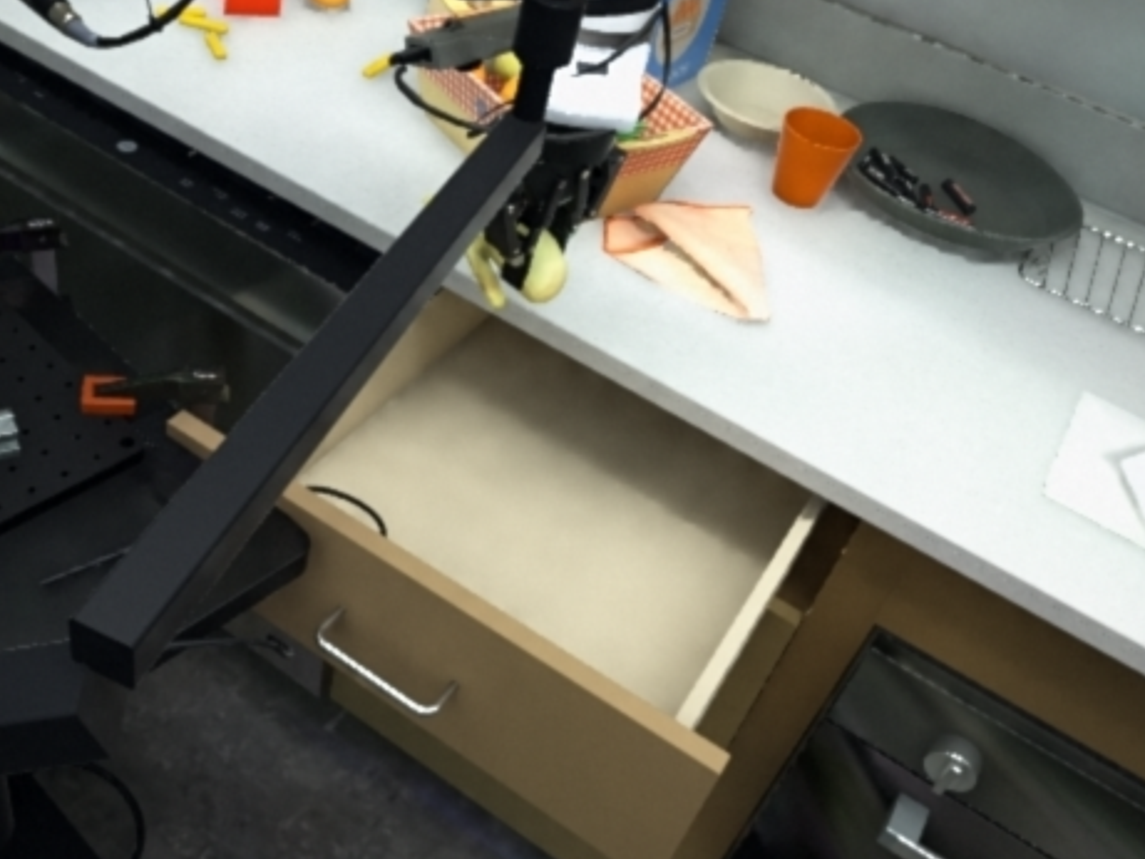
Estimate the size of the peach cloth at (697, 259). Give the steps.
True size ≈ 14.9 cm
Edges: (603, 252), (762, 264)
Size in the image = √((762 - 603)² + (264 - 252)²) = 159 px
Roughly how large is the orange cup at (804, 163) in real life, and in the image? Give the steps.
True size ≈ 10.4 cm
Edges: (785, 203), (830, 112)
Size in the image = √((830 - 785)² + (203 - 112)²) = 102 px
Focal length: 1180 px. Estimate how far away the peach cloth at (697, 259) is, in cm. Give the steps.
Distance from the camera = focal length × true size / size in the image = 1180 × 14.9 / 159 = 110.6 cm
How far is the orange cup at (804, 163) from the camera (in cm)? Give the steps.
Distance from the camera = focal length × true size / size in the image = 1180 × 10.4 / 102 = 120.3 cm
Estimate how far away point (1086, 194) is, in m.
1.329
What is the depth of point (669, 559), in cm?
104.3
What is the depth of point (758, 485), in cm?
113.4
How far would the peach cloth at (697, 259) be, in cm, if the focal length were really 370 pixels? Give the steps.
Distance from the camera = focal length × true size / size in the image = 370 × 14.9 / 159 = 34.7 cm
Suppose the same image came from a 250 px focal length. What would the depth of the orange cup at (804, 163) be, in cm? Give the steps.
Distance from the camera = focal length × true size / size in the image = 250 × 10.4 / 102 = 25.5 cm
